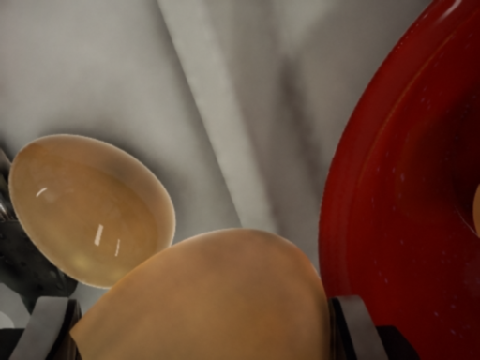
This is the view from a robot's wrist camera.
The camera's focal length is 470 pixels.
- forward gripper travel left to the egg at column 106, row 195 (millimeters): 59
- side shift to align with the egg at column 106, row 195 (millimeters): left 36
